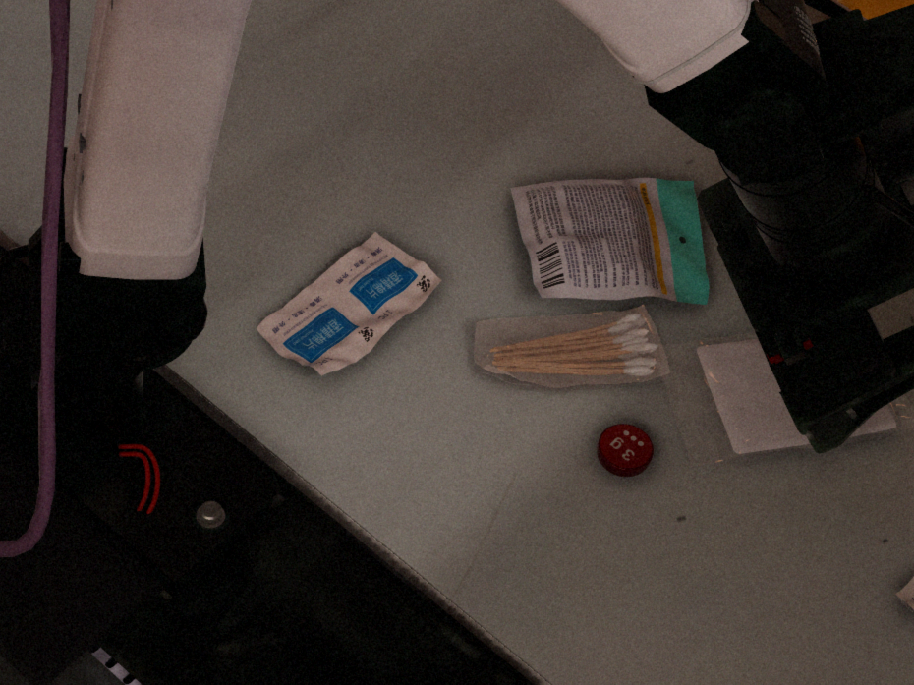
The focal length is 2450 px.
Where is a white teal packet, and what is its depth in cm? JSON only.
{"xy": [637, 222], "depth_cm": 124.7}
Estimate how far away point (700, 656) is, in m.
1.122
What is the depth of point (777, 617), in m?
1.139
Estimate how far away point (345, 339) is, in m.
1.199
